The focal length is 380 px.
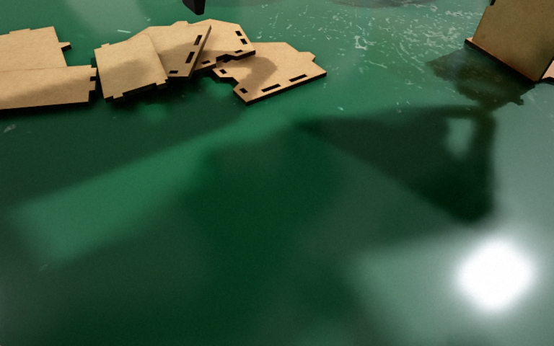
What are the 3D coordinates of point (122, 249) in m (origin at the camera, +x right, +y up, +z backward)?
(-0.056, -0.028, -0.138)

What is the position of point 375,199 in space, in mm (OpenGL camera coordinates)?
(42, -11, -160)

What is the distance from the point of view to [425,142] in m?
0.187

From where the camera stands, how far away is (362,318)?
0.125 meters

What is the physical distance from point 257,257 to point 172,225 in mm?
36

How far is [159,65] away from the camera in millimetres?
206

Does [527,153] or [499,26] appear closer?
[527,153]

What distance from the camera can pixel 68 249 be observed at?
13.7 cm

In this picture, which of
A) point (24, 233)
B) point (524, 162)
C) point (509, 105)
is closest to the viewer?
point (24, 233)

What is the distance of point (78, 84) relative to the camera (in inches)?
7.83

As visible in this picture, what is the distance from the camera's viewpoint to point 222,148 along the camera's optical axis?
0.177 m

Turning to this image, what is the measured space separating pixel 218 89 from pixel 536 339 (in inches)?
6.95

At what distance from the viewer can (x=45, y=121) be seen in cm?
18.5

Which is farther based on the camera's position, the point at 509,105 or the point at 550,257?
the point at 509,105

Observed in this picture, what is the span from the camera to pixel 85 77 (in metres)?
0.203

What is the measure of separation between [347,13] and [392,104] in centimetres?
11.3

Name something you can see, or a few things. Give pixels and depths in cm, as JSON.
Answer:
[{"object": "narrow tan tabbed panel", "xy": [17, 94], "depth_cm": 19.0}, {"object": "slotted tan panel", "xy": [273, 73], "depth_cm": 21.6}]
